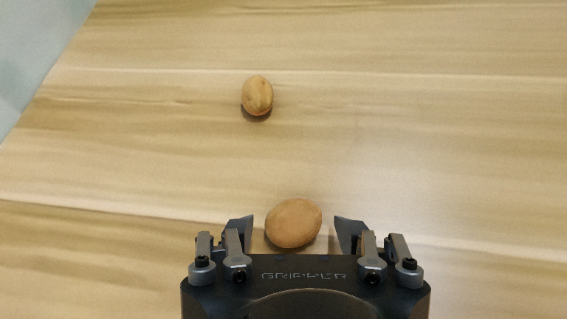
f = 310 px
From the viewpoint of this photo, the brown walnut at pixel [294, 212] is 21.8 centimetres away.
distance from the spot at pixel [349, 235] to the brown walnut at pixel [294, 212] is roughly 5.2 centimetres
Measured from the camera, the spot at pixel [349, 235] is 17.5 centimetres away.
From where the picture was taken, the spot at pixel [196, 314] is about 10.7 centimetres away.
The range from the camera to the spot at pixel [349, 288] is 11.3 centimetres.
The spot at pixel [385, 301] is at a depth of 10.5 centimetres.
The distance between the camera and the spot at pixel [414, 317] comes out to 10.6 centimetres.
Ranking the spot at pixel [190, 306] and the spot at pixel [280, 313] by depth, the farther comes out as the spot at pixel [190, 306].
